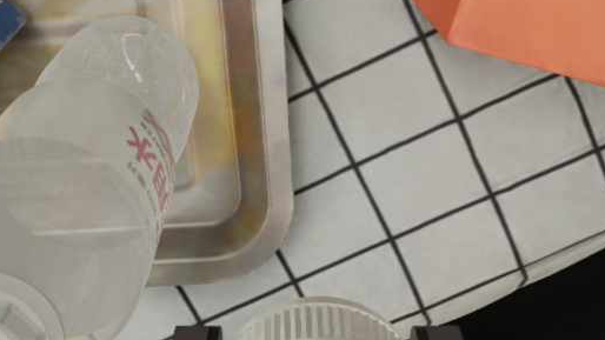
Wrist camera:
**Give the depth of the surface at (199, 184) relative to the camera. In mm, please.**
About 402 millimeters.

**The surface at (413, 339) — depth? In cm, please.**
About 14.2 centimeters.

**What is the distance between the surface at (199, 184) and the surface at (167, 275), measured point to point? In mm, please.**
About 41 millimeters.

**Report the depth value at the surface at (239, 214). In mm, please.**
About 405 millimeters.

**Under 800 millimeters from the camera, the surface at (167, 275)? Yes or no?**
Yes.

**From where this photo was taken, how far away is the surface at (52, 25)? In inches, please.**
About 14.9 inches.

